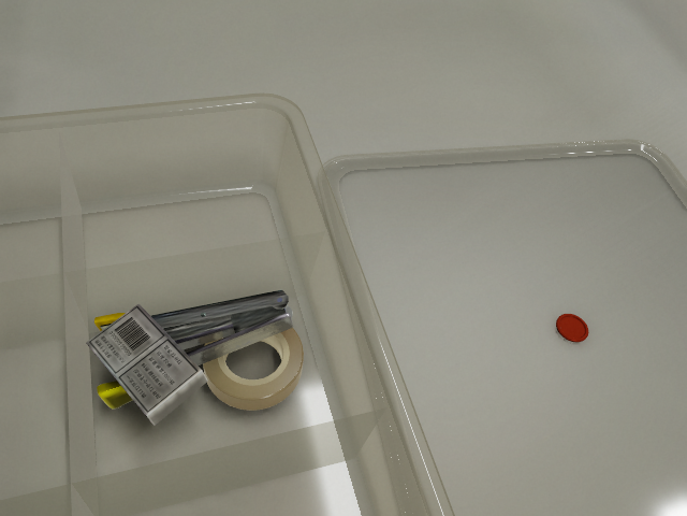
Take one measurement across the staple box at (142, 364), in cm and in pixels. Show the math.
Real size ≈ 2.9 cm
Endpoints: (120, 384), (173, 339)
Size in pixels = √((173 − 120)² + (384 − 339)²) = 70 px
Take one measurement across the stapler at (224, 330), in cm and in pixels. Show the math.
Real size ≈ 2.5 cm
Endpoints: (219, 302), (229, 352)
Size in pixels = √((229 − 219)² + (352 − 302)²) = 51 px
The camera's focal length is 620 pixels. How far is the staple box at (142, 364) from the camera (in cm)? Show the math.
Distance = focal length × real size / size in pixels = 620 × 2.9 / 70 = 25.7 cm
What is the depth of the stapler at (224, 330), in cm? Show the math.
Distance = focal length × real size / size in pixels = 620 × 2.5 / 51 = 30.4 cm
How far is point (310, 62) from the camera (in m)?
0.48
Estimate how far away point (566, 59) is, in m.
0.52
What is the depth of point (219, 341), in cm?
28.6
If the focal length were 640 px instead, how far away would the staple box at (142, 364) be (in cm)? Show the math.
Distance = focal length × real size / size in pixels = 640 × 2.9 / 70 = 26.5 cm
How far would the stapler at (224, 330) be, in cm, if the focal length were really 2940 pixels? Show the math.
Distance = focal length × real size / size in pixels = 2940 × 2.5 / 51 = 144.1 cm
